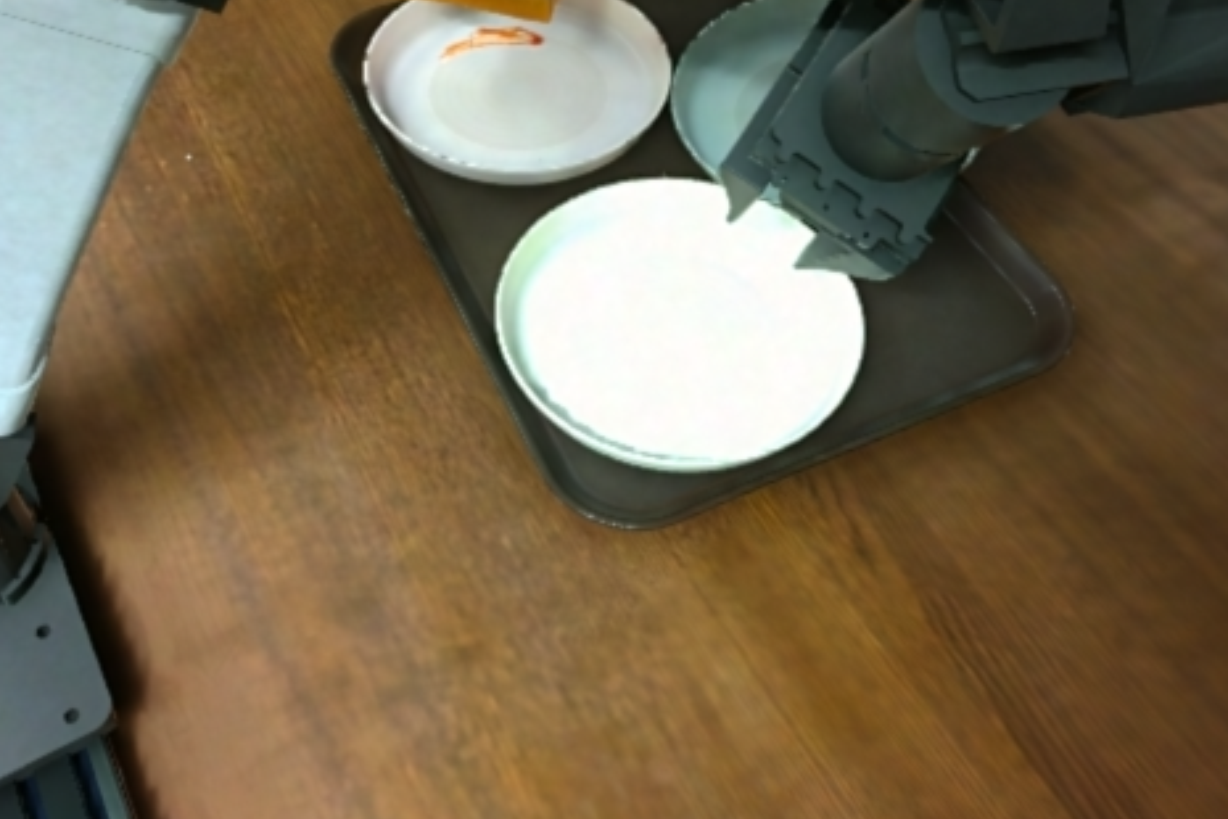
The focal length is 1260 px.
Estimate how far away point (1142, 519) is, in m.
0.590
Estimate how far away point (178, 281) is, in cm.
67.2
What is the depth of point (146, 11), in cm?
31.5
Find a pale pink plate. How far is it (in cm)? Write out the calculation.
Location: (537, 128)
Edge pixels: (372, 103), (670, 67)
Apparent span = √((670 − 372)² + (103 − 67)²) = 300 px
True span ≈ 18.3 cm
Depth = focal length × true span / apparent span = 1260 × 18.3 / 300 = 76.9 cm
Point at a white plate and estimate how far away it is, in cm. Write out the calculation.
Location: (648, 379)
Edge pixels: (497, 324), (862, 324)
Apparent span = 862 − 497 = 365 px
True span ≈ 18.6 cm
Depth = focal length × true span / apparent span = 1260 × 18.6 / 365 = 64.2 cm
